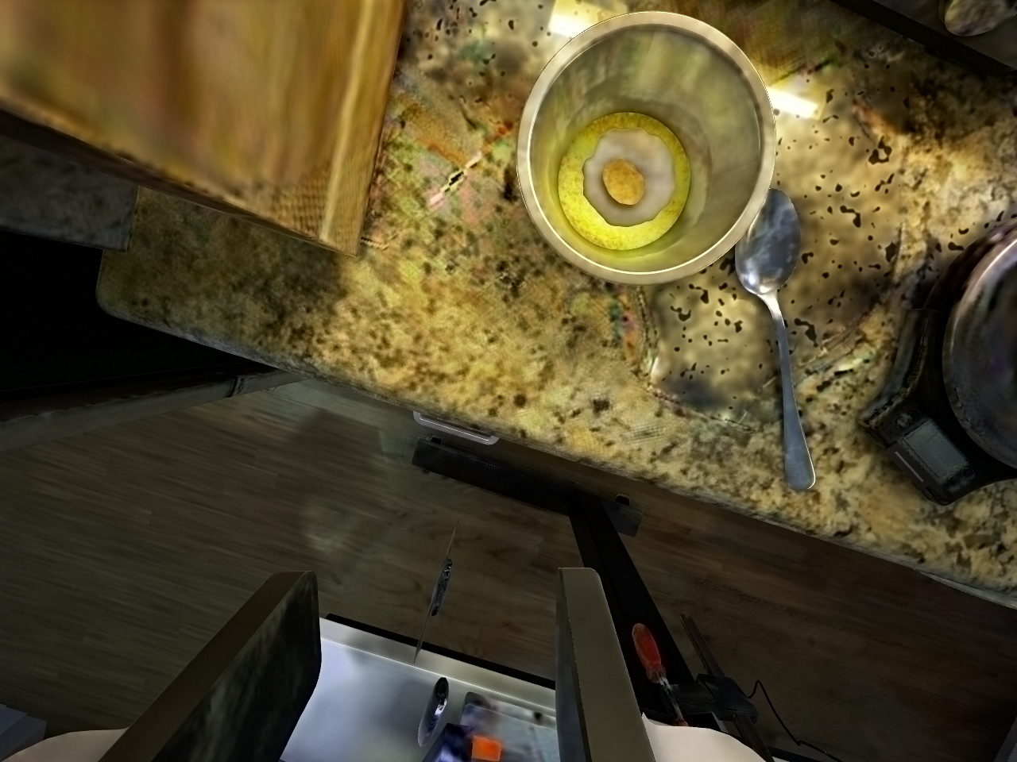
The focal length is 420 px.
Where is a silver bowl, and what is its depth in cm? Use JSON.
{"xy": [674, 90], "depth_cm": 24.5}
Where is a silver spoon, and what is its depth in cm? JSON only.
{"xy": [779, 227], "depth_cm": 26.5}
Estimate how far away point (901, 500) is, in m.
0.299
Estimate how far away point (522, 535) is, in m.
1.264
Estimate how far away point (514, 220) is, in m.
0.278
